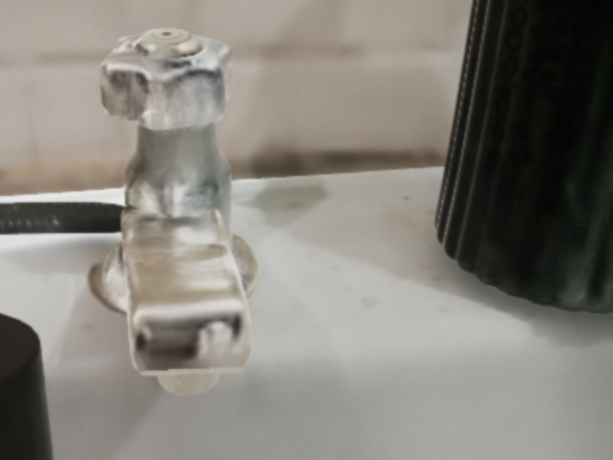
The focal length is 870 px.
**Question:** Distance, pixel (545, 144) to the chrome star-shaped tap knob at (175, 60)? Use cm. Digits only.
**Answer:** 9.4

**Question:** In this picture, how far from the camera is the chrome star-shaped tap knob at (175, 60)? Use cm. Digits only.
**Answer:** 20.9

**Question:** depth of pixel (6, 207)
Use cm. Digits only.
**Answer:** 26.8

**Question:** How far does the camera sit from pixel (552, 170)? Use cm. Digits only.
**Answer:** 22.3

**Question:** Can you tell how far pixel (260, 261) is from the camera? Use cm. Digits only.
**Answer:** 26.0

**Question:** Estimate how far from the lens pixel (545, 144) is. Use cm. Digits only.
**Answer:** 22.1

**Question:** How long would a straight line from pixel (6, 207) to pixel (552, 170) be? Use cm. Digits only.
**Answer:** 16.2

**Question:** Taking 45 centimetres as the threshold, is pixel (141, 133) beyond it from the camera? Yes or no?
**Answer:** no

